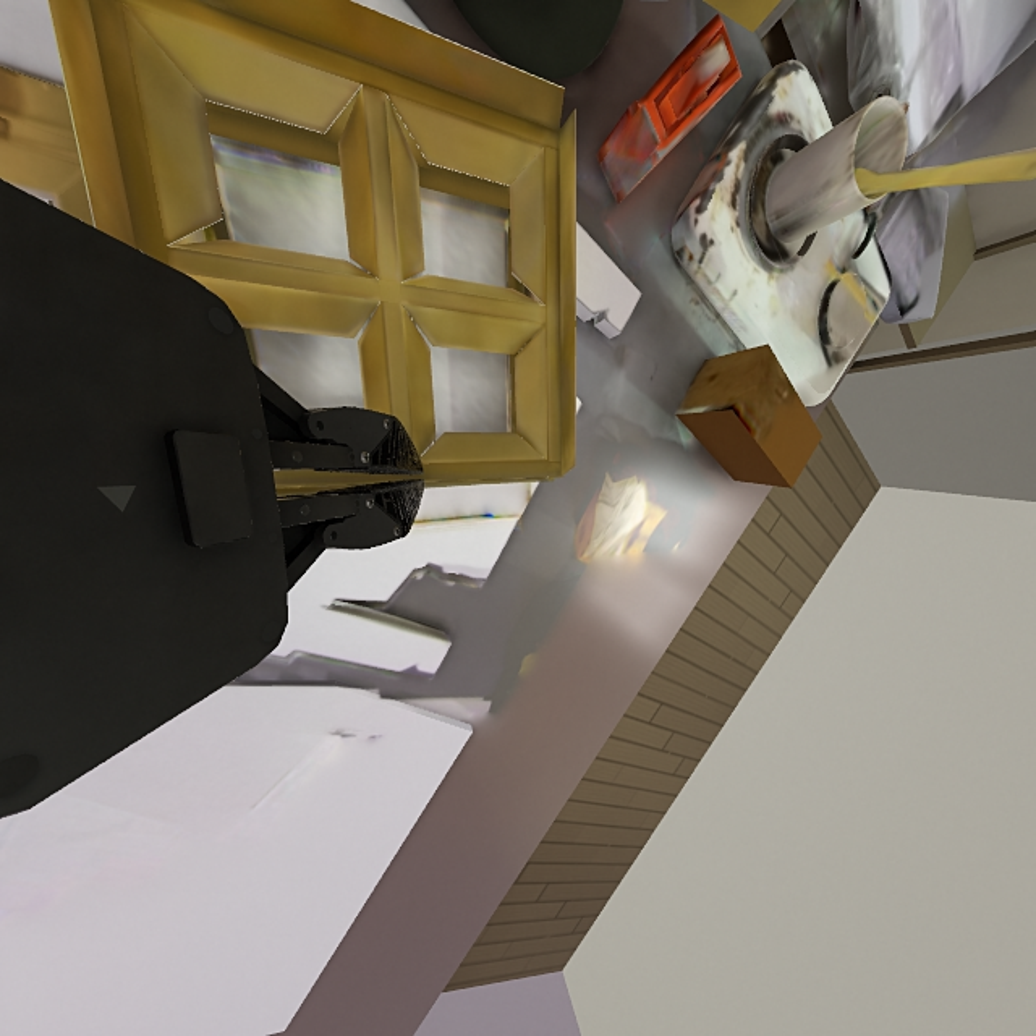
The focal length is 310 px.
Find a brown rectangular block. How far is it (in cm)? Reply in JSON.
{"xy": [756, 395], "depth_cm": 35.3}
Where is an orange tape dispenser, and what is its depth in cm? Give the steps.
Pixel: (674, 94)
Edge pixels: (649, 90), (690, 129)
Size in the image = √((690 - 649)² + (129 - 90)²) = 57 px
Actual size ≈ 5.0 cm
Distance from the camera = focal length · actual size / size in the image = 310 · 5.0 / 57 = 27.2 cm
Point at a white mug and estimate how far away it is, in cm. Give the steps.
Pixel: (829, 165)
Edge pixels: (820, 137), (866, 205)
Size in the image = √((866 - 820)² + (205 - 137)²) = 82 px
Actual size ≈ 8.0 cm
Distance from the camera = focal length · actual size / size in the image = 310 · 8.0 / 82 = 30.2 cm
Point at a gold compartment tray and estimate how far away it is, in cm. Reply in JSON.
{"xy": [230, 63], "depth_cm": 15.9}
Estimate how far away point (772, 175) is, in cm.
34.5
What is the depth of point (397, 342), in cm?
19.8
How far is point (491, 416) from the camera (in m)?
0.314
